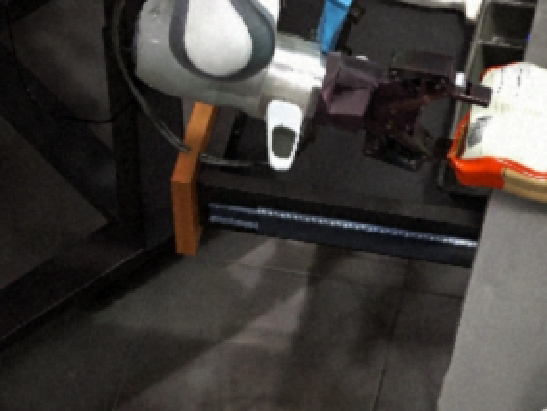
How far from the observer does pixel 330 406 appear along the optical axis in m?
5.45

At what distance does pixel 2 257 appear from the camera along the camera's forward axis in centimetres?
560.6

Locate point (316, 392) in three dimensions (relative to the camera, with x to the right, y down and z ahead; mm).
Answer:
(51, 220, 5466)

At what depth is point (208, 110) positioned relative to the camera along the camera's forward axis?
4608 mm

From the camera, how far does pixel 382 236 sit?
4.57 meters

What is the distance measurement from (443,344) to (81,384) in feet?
1.41

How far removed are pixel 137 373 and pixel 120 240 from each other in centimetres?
15.8

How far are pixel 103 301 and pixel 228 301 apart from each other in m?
0.15

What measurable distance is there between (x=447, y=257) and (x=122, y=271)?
976 millimetres

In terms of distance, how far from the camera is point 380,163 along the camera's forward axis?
4.66m

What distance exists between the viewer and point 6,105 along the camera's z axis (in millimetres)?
5620

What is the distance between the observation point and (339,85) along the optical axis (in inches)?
175.33

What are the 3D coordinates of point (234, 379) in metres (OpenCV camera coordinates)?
(-0.046, 0.204, 5.482)

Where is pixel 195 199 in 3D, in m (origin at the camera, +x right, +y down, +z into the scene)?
(-0.077, -0.006, 4.596)

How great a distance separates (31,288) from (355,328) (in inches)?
15.35

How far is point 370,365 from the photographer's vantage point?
5488 millimetres

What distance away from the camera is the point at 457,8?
187.89 inches

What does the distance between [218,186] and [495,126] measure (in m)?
0.29
